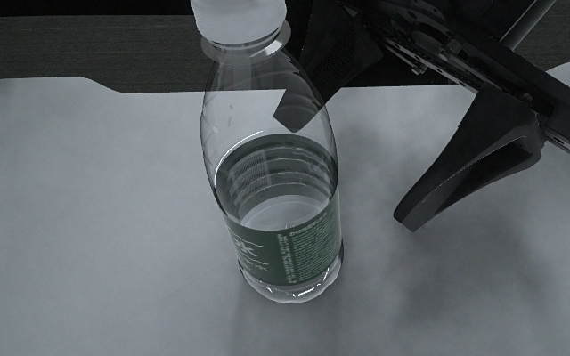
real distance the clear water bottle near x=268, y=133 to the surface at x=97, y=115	27.1 centimeters
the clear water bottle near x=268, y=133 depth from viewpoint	18.8 centimeters
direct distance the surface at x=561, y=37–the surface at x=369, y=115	144.6 centimeters
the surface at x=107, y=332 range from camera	28.9 centimeters
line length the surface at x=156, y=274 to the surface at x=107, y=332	4.2 centimeters
